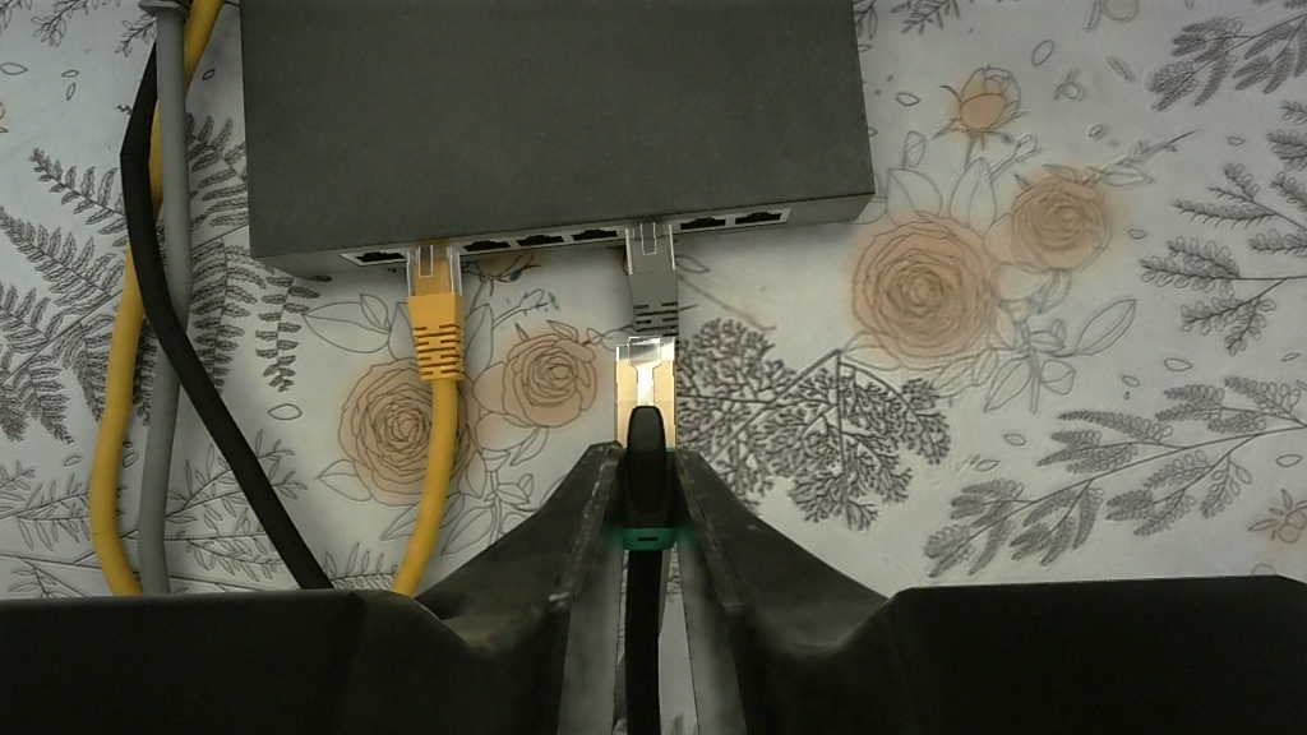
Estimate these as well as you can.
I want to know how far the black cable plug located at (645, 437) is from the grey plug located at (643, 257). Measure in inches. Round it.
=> about 3 inches
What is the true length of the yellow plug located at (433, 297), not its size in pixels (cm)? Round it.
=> about 4 centimeters
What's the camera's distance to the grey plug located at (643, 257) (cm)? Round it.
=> about 21 centimeters
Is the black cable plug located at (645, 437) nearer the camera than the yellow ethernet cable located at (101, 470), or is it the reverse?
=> the black cable plug
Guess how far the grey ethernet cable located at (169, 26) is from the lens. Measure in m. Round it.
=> about 0.20 meters
